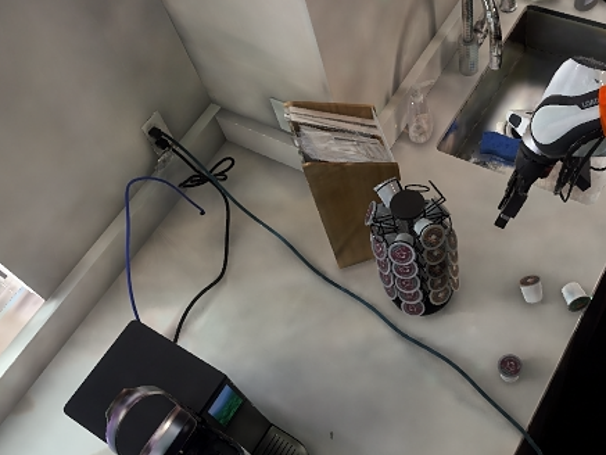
Input: The black coffee maker at pixel x=198, y=439 vs the brown organizer at pixel x=343, y=212: is the first one nearer the camera?
Output: Yes
Input: Who's closer to the camera, the clear plastic pack at pixel x=336, y=147 or the spot at x=574, y=106?
Output: The spot at x=574, y=106
Input: camera to the spot at x=506, y=258 distance pls
Output: Approximately 1.60 metres
Input: What's the range from the camera to the spot at x=544, y=82?
Output: Approximately 2.04 metres
Input: How far from the camera would you say the spot at x=15, y=185 is?
Output: Approximately 1.49 metres
